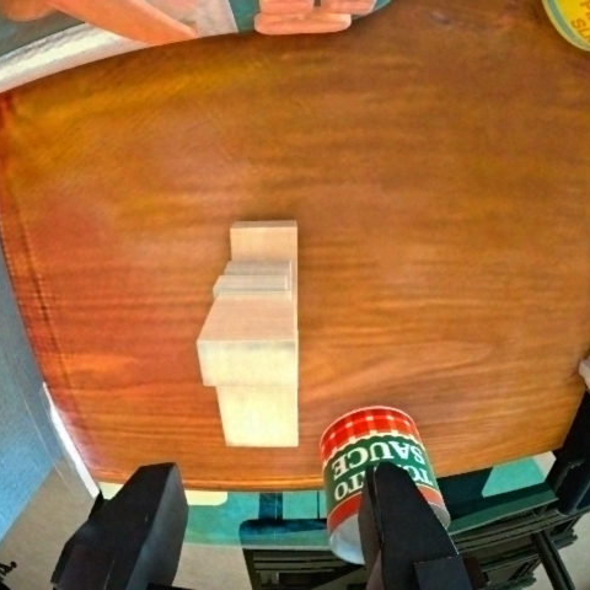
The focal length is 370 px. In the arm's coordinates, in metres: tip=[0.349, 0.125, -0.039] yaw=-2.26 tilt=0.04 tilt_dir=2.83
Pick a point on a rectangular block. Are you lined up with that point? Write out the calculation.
Rectangular block: at (234, 267)
Going straight down, the gripper lands at: (273, 401)
Gap right in the picture ~ -0.018 m
Gap up in the picture ~ 0.036 m
Picture right, in the arm's axes = (cos(yaw), sin(yaw)) = (cos(-2.26), sin(-2.26)) = (-0.636, -0.772)
Picture up, in the arm's axes = (-sin(yaw), cos(yaw)) = (0.772, -0.636)
Move = gap right * picture right + gap up * picture up = -0.018 * (-0.636, -0.772) + 0.036 * (0.772, -0.636) = (0.039, -0.009) m
New position = tip + move = (0.349, 0.125) + (0.039, -0.009) = (0.388, 0.116) m
Distance to move = sqrt(0.039**2 + (-0.009)**2) = 0.040 m
Lined up (within 0.02 m)? 0.040 >= 0.02, so no
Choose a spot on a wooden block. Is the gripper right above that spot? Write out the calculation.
Wooden block: at (243, 339)
Going straight down, the gripper lands at: (273, 401)
Gap right in the picture ~ -0.007 m
Gap up in the picture ~ 0.036 m
Picture right, in the arm's axes = (cos(yaw), sin(yaw)) = (cos(-2.26), sin(-2.26)) = (-0.636, -0.772)
Picture up, in the arm's axes = (-sin(yaw), cos(yaw)) = (0.772, -0.636)
Move = gap right * picture right + gap up * picture up = -0.007 * (-0.636, -0.772) + 0.036 * (0.772, -0.636) = (0.032, -0.017) m
New position = tip + move = (0.349, 0.125) + (0.032, -0.017) = (0.381, 0.108) m
Distance to move = sqrt(0.032**2 + (-0.017)**2) = 0.036 m
Lined up (within 0.02 m)? 0.036 >= 0.02, so no
